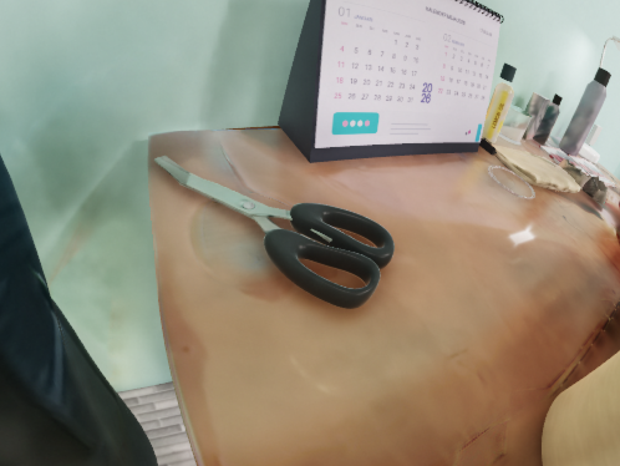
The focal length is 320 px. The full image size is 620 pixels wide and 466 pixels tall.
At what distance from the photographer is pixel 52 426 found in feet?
0.445

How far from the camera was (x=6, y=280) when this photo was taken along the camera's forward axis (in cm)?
11.9

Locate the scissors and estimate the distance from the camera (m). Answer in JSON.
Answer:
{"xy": [314, 222], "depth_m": 0.197}

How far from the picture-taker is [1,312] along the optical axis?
0.113 m

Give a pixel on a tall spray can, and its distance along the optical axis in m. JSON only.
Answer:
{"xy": [579, 131], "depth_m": 0.491}

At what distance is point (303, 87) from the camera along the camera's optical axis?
26.1cm

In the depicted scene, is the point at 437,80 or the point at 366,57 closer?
the point at 366,57

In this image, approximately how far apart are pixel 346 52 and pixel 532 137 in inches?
19.72

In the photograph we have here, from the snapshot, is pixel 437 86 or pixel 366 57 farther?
pixel 437 86

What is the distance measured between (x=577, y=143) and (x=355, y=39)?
611 millimetres

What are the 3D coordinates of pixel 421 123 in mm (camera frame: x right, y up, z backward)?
(117, 114, -309)

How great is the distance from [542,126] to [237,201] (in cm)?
62.0

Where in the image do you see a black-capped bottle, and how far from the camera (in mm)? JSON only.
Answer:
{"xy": [553, 105], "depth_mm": 466}

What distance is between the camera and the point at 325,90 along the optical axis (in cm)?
24.5

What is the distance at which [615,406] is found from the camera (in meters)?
0.079

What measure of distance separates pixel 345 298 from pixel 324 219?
64 mm

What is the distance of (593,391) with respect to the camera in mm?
100

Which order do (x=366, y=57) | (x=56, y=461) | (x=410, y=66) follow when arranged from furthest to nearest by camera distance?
(x=410, y=66)
(x=366, y=57)
(x=56, y=461)

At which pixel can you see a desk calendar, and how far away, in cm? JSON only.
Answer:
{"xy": [407, 71], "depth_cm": 27.0}

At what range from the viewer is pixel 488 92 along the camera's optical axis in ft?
1.096

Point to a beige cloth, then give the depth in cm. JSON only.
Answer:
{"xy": [547, 177], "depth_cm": 34.8}

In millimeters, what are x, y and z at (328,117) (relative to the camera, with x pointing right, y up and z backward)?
(15, 97, -259)
